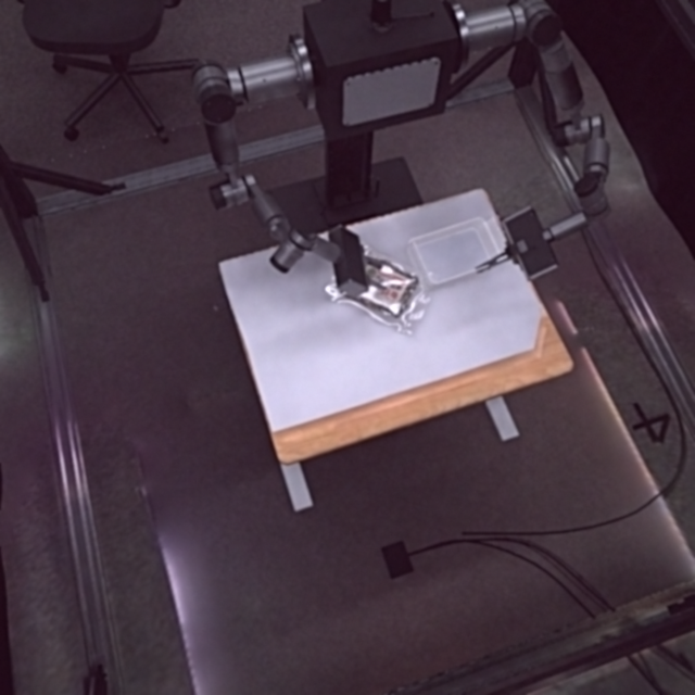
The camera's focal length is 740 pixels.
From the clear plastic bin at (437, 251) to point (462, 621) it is 1.14 metres.
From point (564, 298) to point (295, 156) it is 1.18 metres.
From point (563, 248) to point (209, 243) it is 1.34 metres.
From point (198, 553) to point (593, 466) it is 1.32 metres.
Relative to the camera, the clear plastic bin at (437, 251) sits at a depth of 1.92 metres.
